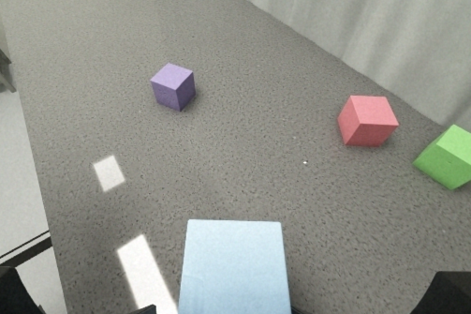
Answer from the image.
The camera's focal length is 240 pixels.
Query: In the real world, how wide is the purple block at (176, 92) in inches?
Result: Roughly 3.1in
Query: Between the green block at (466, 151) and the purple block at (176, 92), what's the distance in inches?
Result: Roughly 15.8in
